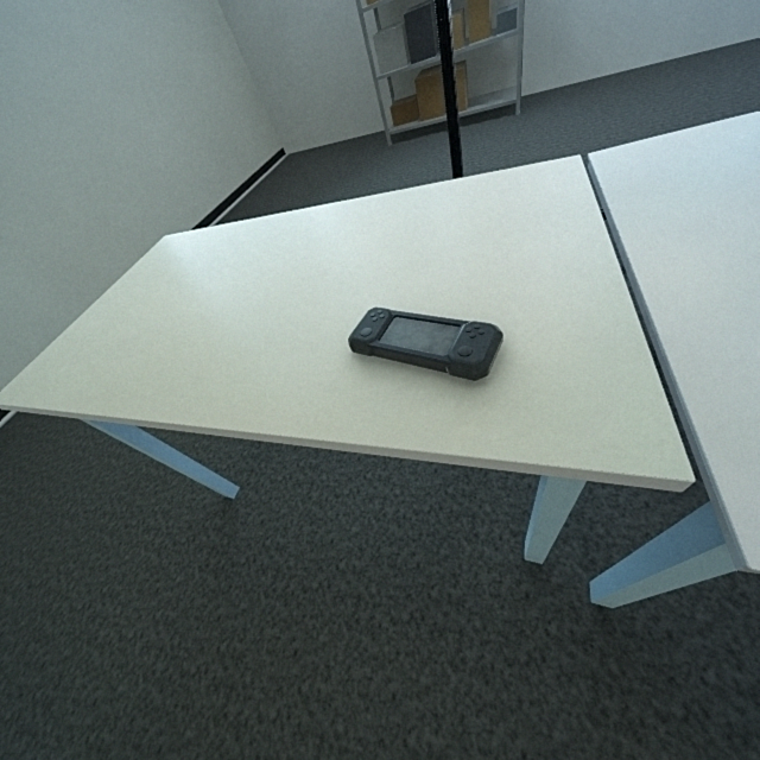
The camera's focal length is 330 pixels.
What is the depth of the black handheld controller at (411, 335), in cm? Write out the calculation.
Real span ≈ 19.8 cm
Edges: (358, 323), (497, 355)
Apparent span = sqrt((497 - 358)^2 + (355 - 323)^2) = 143 px
Depth = focal length * real span / apparent span = 330 * 19.8 / 143 = 45.7 cm
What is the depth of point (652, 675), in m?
0.701
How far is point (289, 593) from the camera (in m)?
1.004
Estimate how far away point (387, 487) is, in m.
1.121
